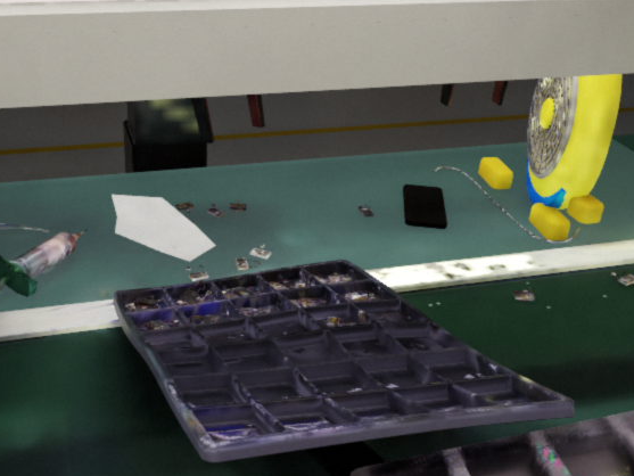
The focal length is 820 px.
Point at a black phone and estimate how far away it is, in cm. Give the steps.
Position in the image: (421, 198)
Endpoints: (404, 206), (444, 206)
Span in the image = 444 - 404 = 40 px
Actual span ≈ 7.6 cm
Distance from the camera = focal length · actual span / span in the image = 820 · 7.6 / 40 = 155.8 cm
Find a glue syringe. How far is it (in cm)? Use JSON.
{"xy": [54, 254], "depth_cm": 127.1}
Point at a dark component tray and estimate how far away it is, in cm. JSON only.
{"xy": [232, 415], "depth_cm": 77.7}
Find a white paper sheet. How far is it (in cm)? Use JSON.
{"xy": [167, 232], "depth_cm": 139.6}
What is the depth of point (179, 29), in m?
0.581
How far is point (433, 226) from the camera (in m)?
1.449
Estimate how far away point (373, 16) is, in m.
0.614
